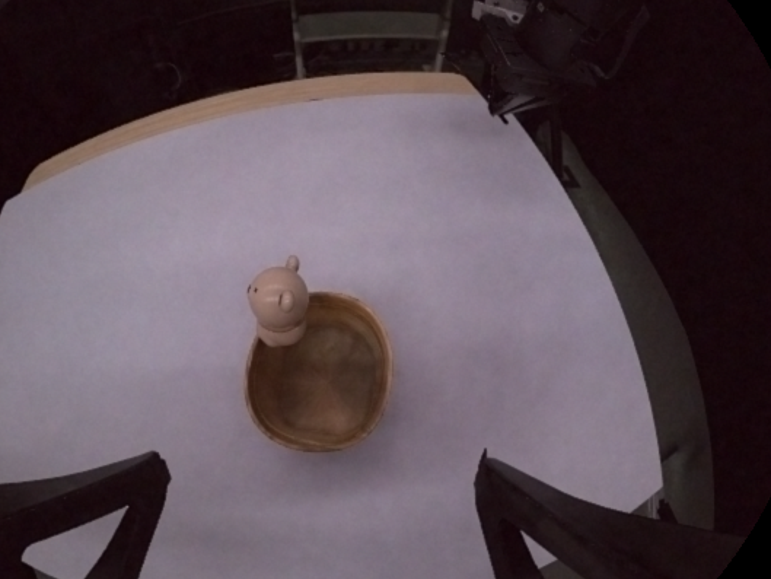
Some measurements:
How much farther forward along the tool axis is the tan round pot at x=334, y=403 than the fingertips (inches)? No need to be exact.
About 4 inches

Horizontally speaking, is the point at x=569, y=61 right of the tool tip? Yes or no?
Yes

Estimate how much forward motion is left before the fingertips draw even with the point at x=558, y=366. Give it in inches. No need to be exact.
About 5 inches

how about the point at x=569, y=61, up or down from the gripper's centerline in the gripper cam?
Up

